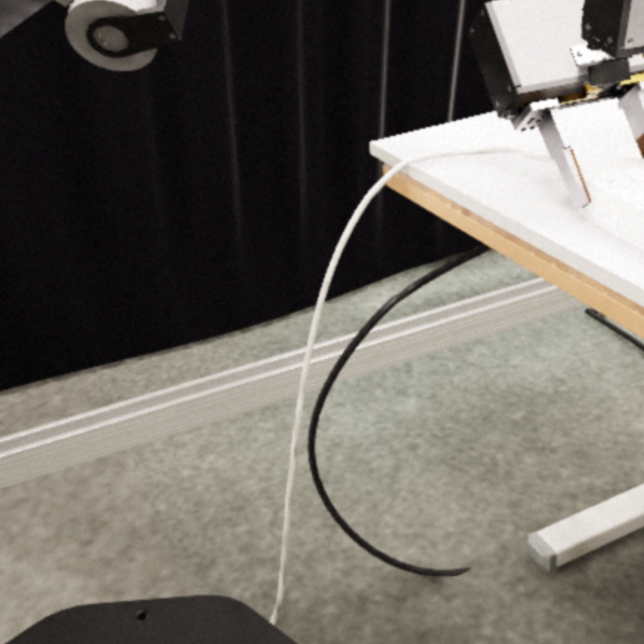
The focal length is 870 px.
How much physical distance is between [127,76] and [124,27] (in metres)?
0.826

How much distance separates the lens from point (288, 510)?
995mm

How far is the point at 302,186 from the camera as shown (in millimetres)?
1766

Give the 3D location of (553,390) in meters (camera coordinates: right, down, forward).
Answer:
(0.424, 0.126, 1.598)

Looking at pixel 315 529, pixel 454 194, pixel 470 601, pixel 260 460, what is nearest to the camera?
pixel 454 194

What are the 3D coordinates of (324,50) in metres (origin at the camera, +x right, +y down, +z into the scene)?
(0.004, -0.524, 1.666)

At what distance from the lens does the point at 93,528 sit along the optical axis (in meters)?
1.414

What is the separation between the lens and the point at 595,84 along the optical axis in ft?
2.175

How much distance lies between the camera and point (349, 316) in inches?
75.76

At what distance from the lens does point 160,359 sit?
1851mm

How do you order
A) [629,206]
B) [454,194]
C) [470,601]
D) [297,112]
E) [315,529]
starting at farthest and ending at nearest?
1. [297,112]
2. [315,529]
3. [470,601]
4. [454,194]
5. [629,206]

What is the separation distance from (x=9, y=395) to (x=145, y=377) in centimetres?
27.6

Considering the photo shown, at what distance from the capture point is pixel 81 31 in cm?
72.9

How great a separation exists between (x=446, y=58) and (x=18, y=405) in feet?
3.636

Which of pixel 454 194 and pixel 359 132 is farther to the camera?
pixel 359 132

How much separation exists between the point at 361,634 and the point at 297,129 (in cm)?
94.0

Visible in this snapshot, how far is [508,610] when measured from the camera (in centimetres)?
117.5

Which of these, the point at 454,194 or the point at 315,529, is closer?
the point at 454,194

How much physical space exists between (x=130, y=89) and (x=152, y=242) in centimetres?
31.2

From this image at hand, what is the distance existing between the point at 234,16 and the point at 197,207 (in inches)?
14.51

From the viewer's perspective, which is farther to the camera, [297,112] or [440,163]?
[297,112]

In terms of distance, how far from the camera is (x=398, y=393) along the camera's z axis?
164.5cm

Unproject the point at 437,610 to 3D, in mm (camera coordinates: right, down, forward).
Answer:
(156, 388, 1189)
